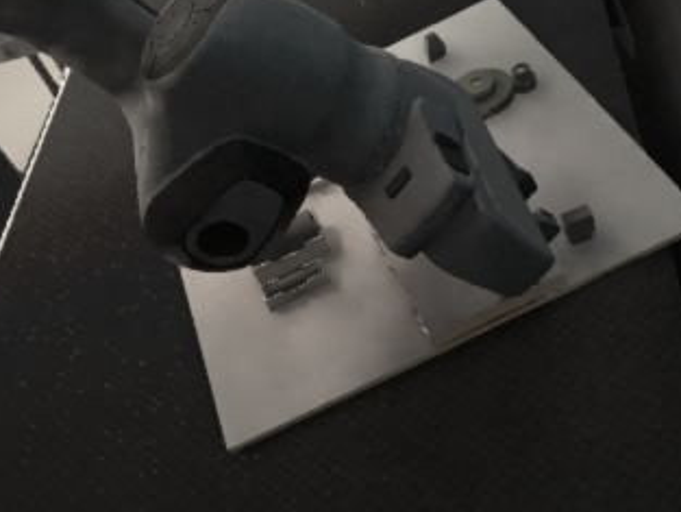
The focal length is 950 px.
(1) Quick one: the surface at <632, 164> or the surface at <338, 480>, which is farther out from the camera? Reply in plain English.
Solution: The surface at <632, 164>, it's more distant.
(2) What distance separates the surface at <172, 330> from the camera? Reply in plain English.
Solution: That's 799 millimeters.
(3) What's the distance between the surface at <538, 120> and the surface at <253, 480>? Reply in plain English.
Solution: I get 385 millimeters.
